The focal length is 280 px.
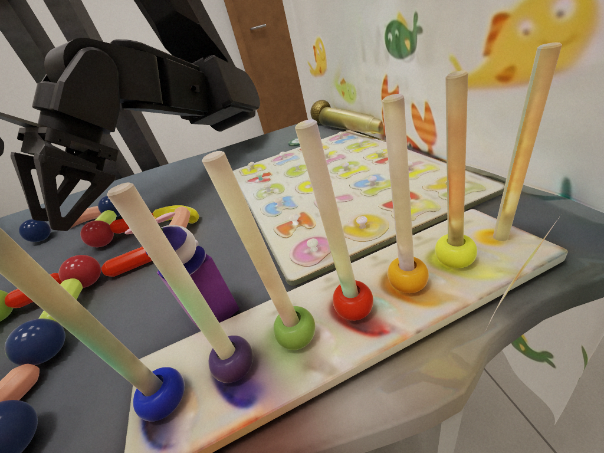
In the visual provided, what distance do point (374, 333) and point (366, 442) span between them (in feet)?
0.180

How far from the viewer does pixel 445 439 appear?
1.555ft

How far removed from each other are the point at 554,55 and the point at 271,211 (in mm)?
263

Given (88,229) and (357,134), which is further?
(357,134)

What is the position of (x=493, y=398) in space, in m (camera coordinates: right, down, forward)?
(0.519, 0.467, 0.760)

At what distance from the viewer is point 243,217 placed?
0.127 m

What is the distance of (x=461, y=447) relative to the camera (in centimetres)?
69.3

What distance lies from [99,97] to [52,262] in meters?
0.225

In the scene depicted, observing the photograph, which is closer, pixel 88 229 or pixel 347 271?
pixel 347 271

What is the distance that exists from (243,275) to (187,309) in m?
0.124

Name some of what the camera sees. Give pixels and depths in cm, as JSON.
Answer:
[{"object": "gold rod", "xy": [318, 111], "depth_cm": 58.1}, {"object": "green bead", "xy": [302, 329], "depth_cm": 16.9}, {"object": "red bead", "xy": [351, 309], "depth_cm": 17.5}, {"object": "purple bead", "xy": [238, 360], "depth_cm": 16.2}, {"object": "wooden number puzzle board", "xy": [280, 245], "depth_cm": 27.7}, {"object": "wooden peg stacker", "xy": [402, 314], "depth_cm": 18.0}]

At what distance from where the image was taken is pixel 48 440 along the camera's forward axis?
0.176 m

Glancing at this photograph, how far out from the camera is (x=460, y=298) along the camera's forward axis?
0.589 ft

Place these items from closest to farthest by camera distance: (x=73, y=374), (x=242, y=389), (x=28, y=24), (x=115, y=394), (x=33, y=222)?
(x=242, y=389), (x=115, y=394), (x=73, y=374), (x=33, y=222), (x=28, y=24)

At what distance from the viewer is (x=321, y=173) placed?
12.9 cm

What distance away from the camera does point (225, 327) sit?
205mm

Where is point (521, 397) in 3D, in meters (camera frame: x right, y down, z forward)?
(0.586, 0.457, 0.747)

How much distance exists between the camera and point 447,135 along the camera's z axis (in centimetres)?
15.3
